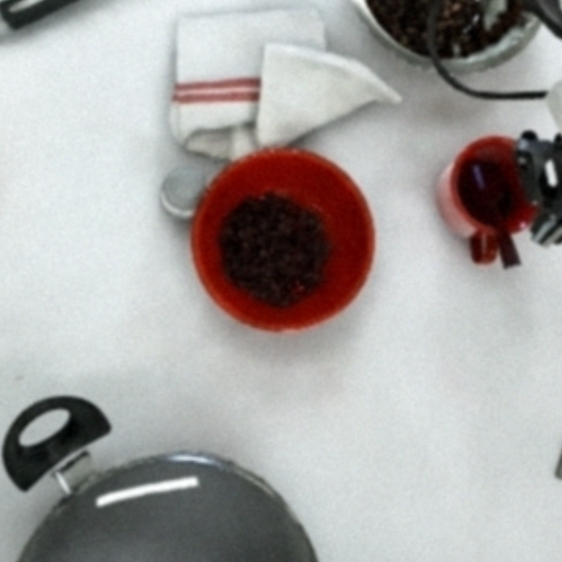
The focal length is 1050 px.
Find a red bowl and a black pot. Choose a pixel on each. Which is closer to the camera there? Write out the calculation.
Red bowl: pixel (342, 266), depth ≈ 97.3 cm
Black pot: pixel (14, 457), depth ≈ 80.4 cm
Compare the depths: 80.4 < 97.3
Answer: black pot
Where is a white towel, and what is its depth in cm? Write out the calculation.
Pixel: (221, 110)
Edge pixels: (253, 13), (294, 138)
Span in the image = √((294 - 253)² + (138 - 13)²) = 132 px
Actual span ≈ 12.7 cm
Distance from the camera = focal length · actual span / span in the image = 1050 · 12.7 / 132 = 101.0 cm
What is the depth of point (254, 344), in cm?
96.5
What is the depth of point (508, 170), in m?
1.02
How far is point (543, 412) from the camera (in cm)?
100.5
